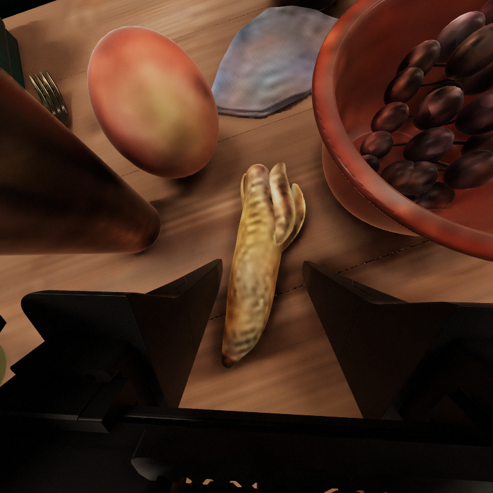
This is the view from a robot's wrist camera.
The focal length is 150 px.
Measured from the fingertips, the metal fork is 0.29 m away.
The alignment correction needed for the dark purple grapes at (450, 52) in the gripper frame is 0.10 m to the right and 0.13 m up.
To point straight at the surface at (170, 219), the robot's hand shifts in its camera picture up.
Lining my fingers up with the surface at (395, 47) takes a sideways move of 0.09 m to the right.
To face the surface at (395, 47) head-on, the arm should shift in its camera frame up.
